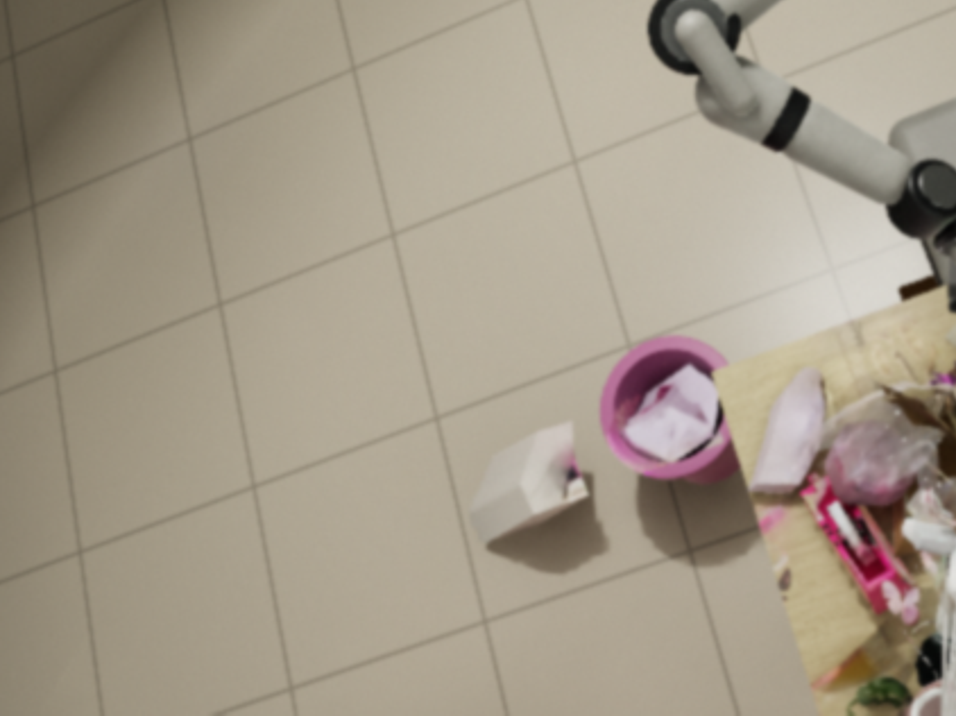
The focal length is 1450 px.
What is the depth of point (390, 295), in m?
2.875
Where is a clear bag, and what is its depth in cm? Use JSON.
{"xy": [877, 474], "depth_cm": 165.7}
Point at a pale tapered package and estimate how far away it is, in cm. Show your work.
Position in the image: (800, 406)
Opposite edges: (776, 491), (812, 367)
Apparent size = √((812 - 776)² + (491 - 367)²) = 129 px
True size ≈ 15.9 cm
Distance from the camera = focal length × true size / apparent size = 1450 × 15.9 / 129 = 178.7 cm
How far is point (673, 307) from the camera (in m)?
2.693
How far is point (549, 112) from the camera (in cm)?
289.0
